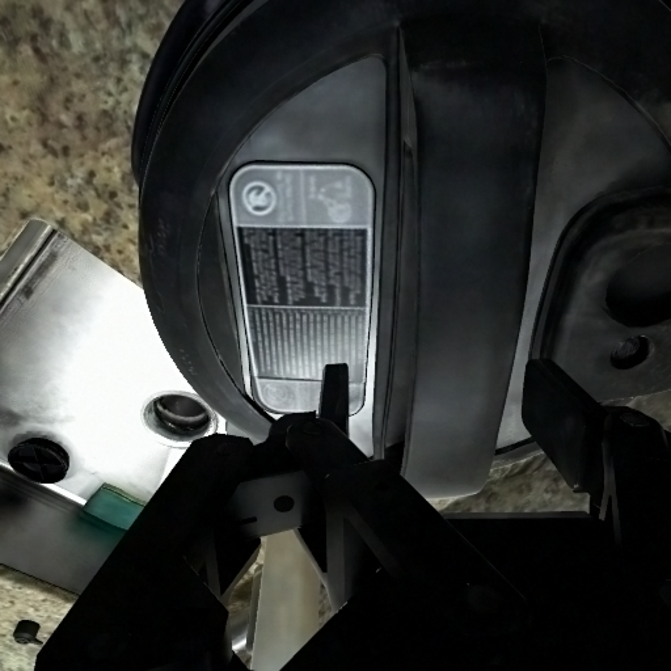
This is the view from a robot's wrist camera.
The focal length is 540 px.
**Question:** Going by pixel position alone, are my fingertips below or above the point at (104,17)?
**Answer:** Below.

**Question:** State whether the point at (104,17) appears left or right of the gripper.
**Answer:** Left.

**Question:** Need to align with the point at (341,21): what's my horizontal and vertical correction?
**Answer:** 2.9 centimeters left, then 10.2 centimeters up.

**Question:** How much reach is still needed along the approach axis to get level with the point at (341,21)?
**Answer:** About 1.5 centimeters.

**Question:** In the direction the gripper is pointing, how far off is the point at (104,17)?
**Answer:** About 24.4 centimeters.

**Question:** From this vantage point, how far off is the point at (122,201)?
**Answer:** About 41.9 centimeters.

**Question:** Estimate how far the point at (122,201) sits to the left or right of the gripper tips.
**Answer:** 19.0 centimeters left.

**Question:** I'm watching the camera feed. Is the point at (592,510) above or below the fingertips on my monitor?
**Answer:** Below.

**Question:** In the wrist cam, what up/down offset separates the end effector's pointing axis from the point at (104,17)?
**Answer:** 14.2 centimeters up.

